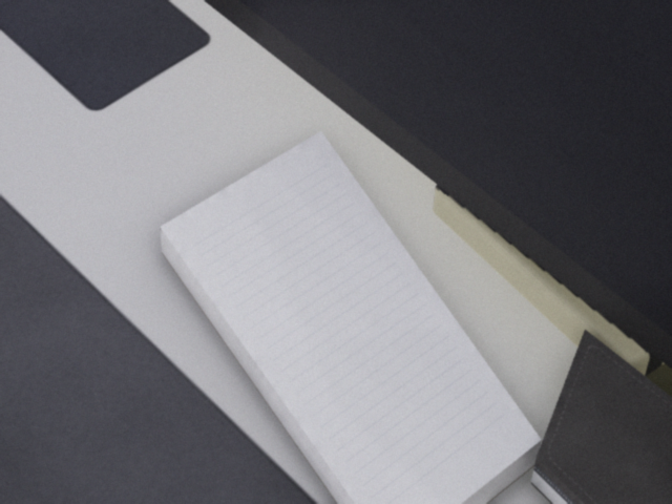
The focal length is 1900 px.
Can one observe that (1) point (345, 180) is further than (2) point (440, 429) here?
Yes

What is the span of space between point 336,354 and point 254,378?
4.6cm

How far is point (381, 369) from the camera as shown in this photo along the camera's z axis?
999mm

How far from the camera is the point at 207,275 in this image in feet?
3.39

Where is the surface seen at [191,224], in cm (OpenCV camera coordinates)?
(-8.0, -1.5, 105.5)

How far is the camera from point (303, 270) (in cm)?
103.7

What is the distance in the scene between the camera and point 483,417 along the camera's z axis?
0.98 m

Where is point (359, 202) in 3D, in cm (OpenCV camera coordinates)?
(1.3, -2.8, 106.8)

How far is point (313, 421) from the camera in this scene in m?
0.98

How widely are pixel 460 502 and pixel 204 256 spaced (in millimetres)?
203

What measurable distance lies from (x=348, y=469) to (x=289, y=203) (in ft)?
0.58

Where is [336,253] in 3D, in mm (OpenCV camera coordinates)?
(0, 1, 1045)

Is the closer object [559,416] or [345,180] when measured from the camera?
[559,416]

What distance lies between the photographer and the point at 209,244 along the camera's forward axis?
1047 mm

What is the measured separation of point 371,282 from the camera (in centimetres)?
103.3

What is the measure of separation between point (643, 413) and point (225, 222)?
253 mm

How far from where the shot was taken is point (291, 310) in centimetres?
102.1

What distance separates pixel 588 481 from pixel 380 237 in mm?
187

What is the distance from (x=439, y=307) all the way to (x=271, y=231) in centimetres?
10.4

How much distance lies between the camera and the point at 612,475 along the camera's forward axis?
960 millimetres

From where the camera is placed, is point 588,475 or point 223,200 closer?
point 588,475
